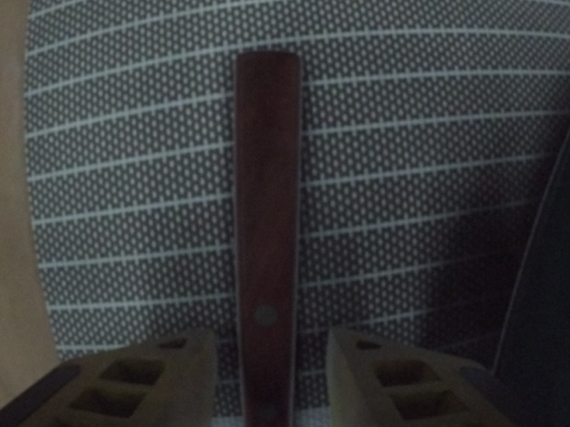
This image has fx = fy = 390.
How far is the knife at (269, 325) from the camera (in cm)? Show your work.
Physical size ≈ 1.4 cm
Endpoints: (237, 325), (295, 325)
Size in the image = 295 - 237 = 58 px
Distance = focal length * physical size / size in the image = 390 * 1.4 / 58 = 9.4 cm
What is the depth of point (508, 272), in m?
0.098
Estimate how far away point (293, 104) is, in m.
0.085
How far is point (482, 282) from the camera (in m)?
0.098
